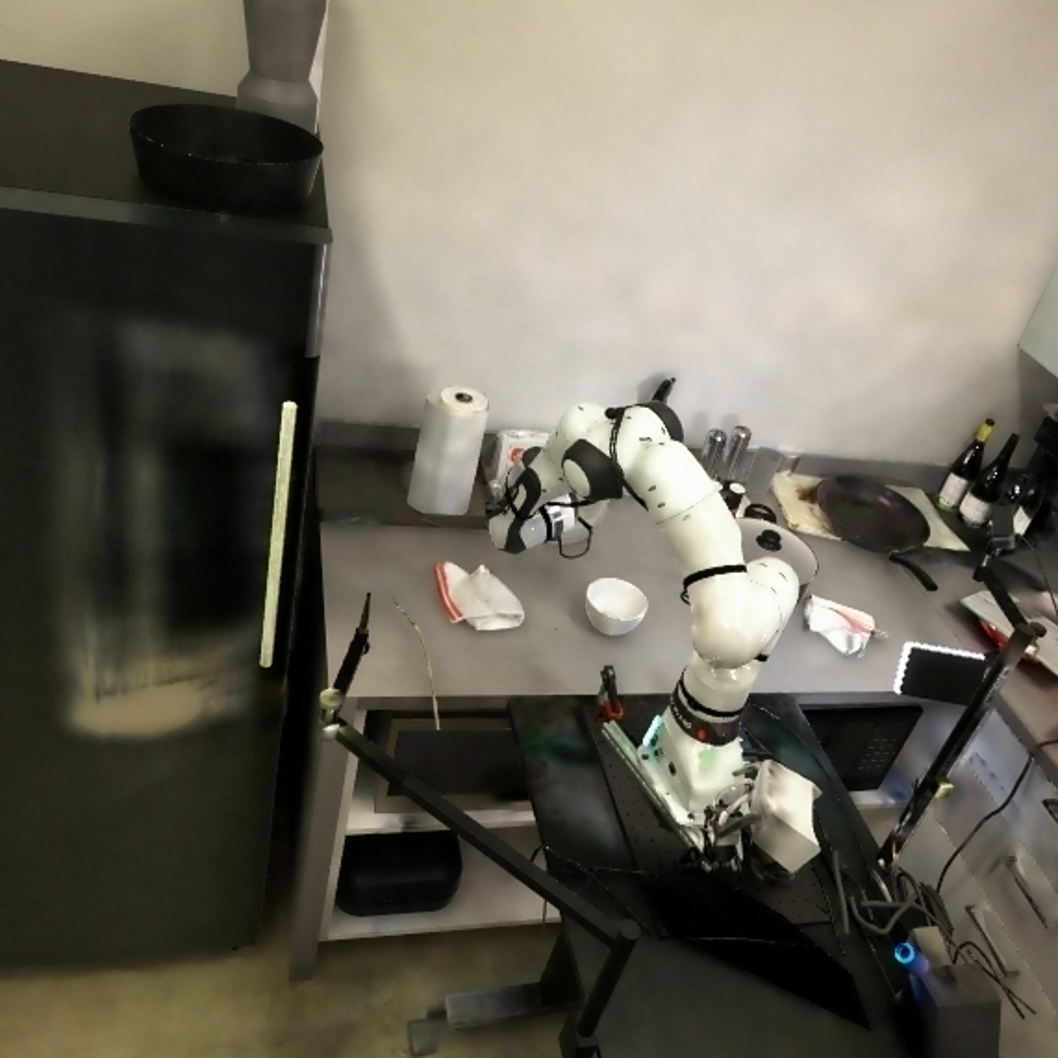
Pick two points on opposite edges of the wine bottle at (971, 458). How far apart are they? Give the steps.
Physical size ≈ 29.5 cm
Endpoints: (943, 509), (993, 419)
Size in the image = √((993 - 943)² + (509 - 419)²) = 103 px
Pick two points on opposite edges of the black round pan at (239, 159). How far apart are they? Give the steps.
Physical size ≈ 25.4 cm
Endpoints: (133, 144), (316, 171)
Size in the image = √((316 - 133)² + (171 - 144)²) = 185 px
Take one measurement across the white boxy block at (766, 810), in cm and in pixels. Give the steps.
Physical size ≈ 15.1 cm
Endpoints: (725, 787), (816, 839)
Size in the image = √((816 - 725)² + (839 - 787)²) = 105 px
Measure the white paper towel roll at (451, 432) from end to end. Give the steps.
Physical size ≈ 29.4 cm
Endpoints: (436, 512), (461, 386)
Size in the image = √((461 - 436)² + (512 - 386)²) = 128 px
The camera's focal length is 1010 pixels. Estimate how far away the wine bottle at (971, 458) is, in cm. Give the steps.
Distance from the camera = focal length · physical size / size in the image = 1010 · 29.5 / 103 = 289.3 cm
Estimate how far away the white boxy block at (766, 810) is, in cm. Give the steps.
Distance from the camera = focal length · physical size / size in the image = 1010 · 15.1 / 105 = 145.2 cm
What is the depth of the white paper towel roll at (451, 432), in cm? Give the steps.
Distance from the camera = focal length · physical size / size in the image = 1010 · 29.4 / 128 = 232.0 cm
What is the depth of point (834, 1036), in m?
1.438
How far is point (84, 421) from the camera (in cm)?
147.0
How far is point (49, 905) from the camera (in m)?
2.027
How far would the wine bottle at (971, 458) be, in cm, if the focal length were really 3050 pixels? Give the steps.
Distance from the camera = focal length · physical size / size in the image = 3050 · 29.5 / 103 = 873.5 cm
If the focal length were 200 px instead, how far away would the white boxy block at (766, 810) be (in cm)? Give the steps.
Distance from the camera = focal length · physical size / size in the image = 200 · 15.1 / 105 = 28.8 cm
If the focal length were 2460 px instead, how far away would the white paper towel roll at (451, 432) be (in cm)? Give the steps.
Distance from the camera = focal length · physical size / size in the image = 2460 · 29.4 / 128 = 565.0 cm
